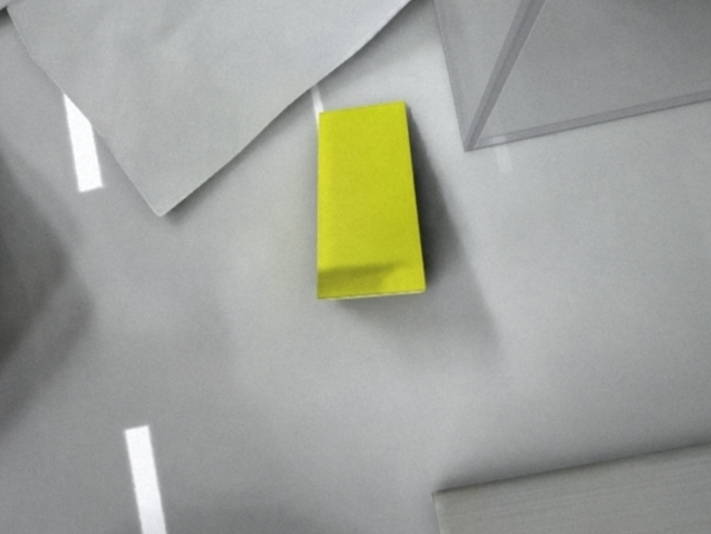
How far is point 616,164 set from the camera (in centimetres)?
13.7

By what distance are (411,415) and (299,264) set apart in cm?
6.2

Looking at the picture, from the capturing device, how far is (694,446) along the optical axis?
0.412 ft

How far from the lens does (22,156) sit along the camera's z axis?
0.522 ft

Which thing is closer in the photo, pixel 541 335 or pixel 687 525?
pixel 687 525

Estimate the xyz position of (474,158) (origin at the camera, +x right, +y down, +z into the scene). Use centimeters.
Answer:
(3.9, -3.5, 14.1)

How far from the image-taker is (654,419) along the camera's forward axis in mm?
129

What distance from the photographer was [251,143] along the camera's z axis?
0.150 metres

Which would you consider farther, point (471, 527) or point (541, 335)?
point (541, 335)

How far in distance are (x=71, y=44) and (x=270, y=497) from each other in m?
0.175

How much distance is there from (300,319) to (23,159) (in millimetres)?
123

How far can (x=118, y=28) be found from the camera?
149 millimetres

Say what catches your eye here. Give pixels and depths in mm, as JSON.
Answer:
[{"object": "yellow block", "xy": [358, 161], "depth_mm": 135}]

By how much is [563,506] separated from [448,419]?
0.123 ft

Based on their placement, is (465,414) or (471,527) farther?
(465,414)

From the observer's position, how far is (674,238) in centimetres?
13.3

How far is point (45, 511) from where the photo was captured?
0.147 metres

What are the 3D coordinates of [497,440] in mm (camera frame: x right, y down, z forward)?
(44, 54, 133)
